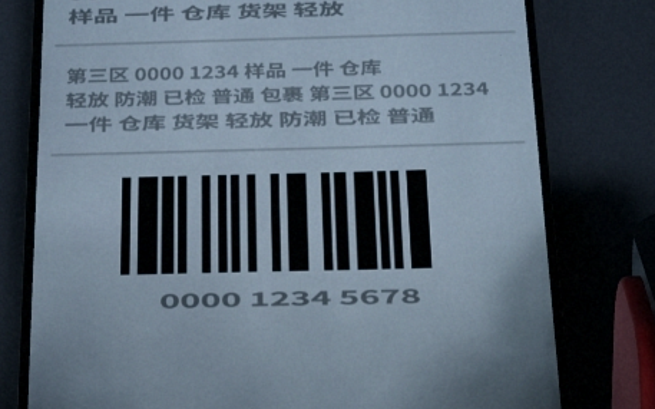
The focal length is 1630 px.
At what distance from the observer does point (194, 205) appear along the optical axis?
0.24 metres

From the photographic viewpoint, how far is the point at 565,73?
0.917 feet

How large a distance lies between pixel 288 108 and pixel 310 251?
24mm

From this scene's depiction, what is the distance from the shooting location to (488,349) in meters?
0.23

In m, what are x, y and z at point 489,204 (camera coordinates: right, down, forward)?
(0.024, 0.000, 0.239)

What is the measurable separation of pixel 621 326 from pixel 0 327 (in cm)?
10.6

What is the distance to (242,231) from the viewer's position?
23.8 cm

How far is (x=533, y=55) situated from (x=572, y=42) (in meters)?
0.03

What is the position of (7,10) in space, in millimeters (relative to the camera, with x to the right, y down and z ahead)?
(-56, -34, 287)

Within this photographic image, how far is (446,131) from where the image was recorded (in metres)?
0.24

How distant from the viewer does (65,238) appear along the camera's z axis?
0.24 m

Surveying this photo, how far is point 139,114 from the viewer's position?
0.25 metres

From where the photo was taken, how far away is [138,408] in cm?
22.7

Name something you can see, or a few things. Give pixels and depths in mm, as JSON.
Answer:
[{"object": "flat black box", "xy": [194, 257], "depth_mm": 236}]
